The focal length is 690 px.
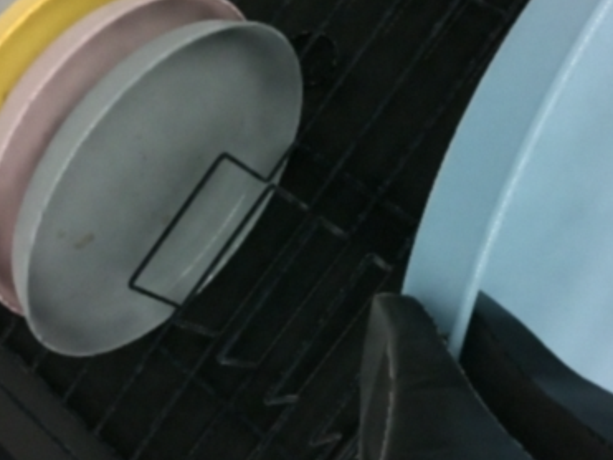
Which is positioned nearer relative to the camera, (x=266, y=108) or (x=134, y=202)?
(x=134, y=202)

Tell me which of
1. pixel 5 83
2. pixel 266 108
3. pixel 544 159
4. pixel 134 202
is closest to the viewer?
pixel 544 159

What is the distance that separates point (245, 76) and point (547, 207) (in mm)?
226

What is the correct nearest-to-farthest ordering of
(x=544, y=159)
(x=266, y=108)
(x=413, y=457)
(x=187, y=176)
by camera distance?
(x=413, y=457) < (x=544, y=159) < (x=187, y=176) < (x=266, y=108)

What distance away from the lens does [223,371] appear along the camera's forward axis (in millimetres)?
411

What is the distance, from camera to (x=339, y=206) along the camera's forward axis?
1.355ft

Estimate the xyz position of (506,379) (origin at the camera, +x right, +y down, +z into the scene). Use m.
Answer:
(0.029, 0.022, 0.102)

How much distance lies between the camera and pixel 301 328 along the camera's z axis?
406mm

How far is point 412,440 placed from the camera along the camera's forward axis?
0.076 meters

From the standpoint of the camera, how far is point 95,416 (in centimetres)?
42.2

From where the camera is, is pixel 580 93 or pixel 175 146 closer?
pixel 580 93

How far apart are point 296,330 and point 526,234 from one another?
26.5 centimetres

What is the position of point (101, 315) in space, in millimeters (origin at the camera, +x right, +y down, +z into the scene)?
(-110, 46, 365)

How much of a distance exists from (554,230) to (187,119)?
0.689 ft

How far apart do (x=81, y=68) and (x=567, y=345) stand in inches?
8.69

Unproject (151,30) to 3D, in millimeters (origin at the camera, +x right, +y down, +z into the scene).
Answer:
(-72, -92, 318)

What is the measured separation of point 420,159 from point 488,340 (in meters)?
0.308

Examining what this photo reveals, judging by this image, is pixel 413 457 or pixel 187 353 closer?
pixel 413 457

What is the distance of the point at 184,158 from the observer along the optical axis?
34.7 centimetres

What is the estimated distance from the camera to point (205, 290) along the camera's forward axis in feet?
1.381

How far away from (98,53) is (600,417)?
0.265m

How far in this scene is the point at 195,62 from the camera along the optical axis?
0.310 m

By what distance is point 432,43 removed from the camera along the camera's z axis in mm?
417
